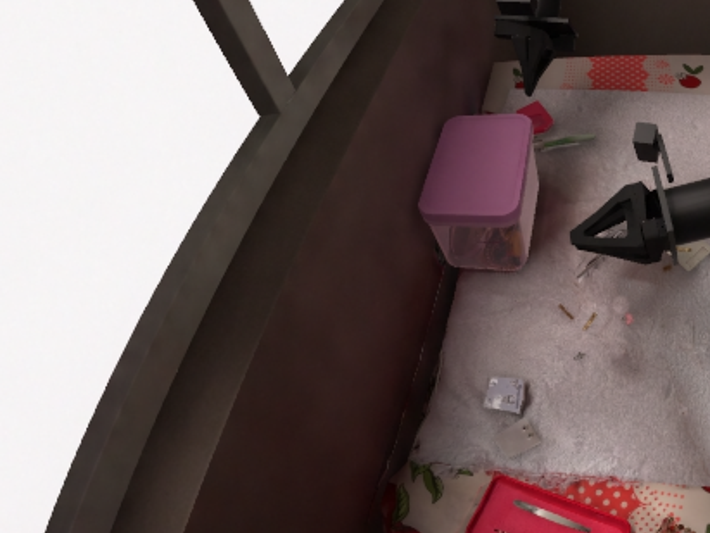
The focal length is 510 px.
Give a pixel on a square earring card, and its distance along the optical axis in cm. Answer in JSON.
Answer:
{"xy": [508, 388], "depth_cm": 52.8}

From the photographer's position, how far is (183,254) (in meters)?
0.377

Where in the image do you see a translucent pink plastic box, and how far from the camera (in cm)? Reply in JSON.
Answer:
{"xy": [515, 254], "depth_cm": 58.7}

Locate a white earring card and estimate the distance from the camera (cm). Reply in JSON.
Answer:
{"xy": [515, 445], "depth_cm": 48.7}

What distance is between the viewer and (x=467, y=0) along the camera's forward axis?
0.737 metres

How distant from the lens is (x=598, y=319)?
1.760 feet

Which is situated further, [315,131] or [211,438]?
[315,131]

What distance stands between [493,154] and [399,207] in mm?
141

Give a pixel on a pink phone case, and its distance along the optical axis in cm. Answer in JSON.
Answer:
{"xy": [536, 528], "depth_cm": 43.6}

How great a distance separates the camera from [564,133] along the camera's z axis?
724mm

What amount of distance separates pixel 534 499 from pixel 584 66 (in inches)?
28.75

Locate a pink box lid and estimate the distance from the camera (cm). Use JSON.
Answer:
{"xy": [481, 183], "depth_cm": 56.4}

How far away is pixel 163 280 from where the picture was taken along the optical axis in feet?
1.209

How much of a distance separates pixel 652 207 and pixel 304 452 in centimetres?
39.5

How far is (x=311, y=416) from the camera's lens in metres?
0.411

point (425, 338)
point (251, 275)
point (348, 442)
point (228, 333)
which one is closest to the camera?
point (228, 333)

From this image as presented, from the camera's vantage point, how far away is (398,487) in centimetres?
51.6

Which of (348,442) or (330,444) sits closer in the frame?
(330,444)

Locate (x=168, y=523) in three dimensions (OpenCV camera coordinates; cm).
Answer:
(-12.2, 16.4, 28.7)

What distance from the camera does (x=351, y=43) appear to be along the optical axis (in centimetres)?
54.5

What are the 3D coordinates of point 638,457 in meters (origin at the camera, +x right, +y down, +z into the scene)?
(0.276, 0.197, 0.433)

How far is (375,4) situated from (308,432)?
1.651ft
